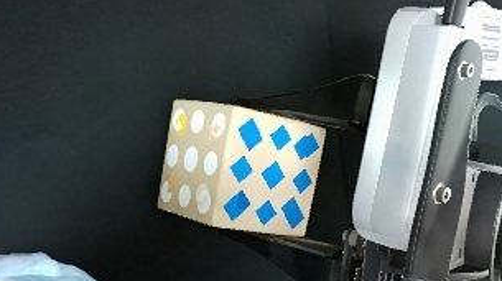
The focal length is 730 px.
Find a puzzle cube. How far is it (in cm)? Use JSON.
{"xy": [203, 152], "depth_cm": 34.4}
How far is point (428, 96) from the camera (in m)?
0.249
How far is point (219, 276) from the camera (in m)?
0.408
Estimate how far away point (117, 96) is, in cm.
35.2
